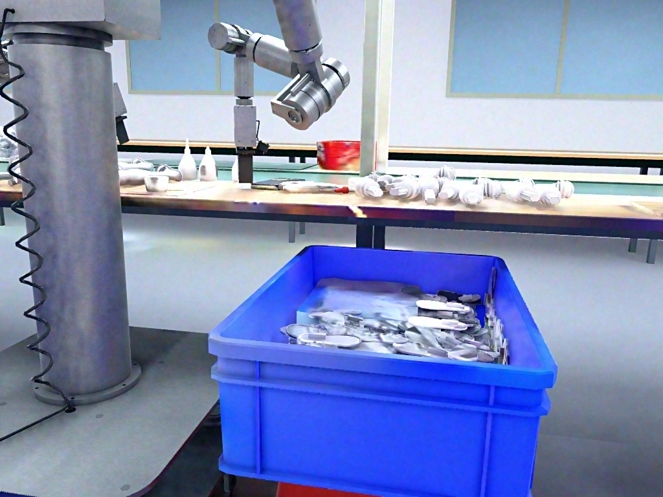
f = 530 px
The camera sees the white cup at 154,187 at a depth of 109.1cm.
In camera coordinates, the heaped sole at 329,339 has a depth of 77.6cm.
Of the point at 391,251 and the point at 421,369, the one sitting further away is the point at 391,251.
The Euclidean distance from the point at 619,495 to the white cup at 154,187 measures 135.5cm.
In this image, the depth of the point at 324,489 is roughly 75.8cm.
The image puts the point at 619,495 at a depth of 136.1cm.
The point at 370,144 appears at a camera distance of 124.5cm.
